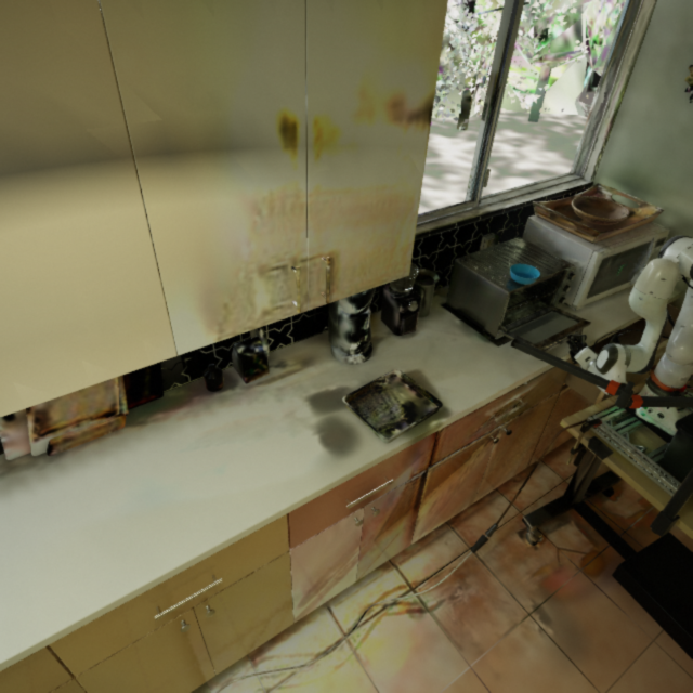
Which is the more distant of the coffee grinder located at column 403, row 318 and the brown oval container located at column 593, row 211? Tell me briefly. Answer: The brown oval container is the farther one.
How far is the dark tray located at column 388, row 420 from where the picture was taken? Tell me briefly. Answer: Roughly 1.7m from the viewpoint.
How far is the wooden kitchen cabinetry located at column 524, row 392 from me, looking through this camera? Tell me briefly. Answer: It's 2.0m away.
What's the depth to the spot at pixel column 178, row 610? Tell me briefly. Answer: Roughly 1.4m from the viewpoint.
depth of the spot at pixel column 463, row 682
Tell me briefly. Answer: The spot at pixel column 463, row 682 sits about 2.0m away.
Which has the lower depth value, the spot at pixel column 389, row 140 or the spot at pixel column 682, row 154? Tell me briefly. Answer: The spot at pixel column 389, row 140 is closest.
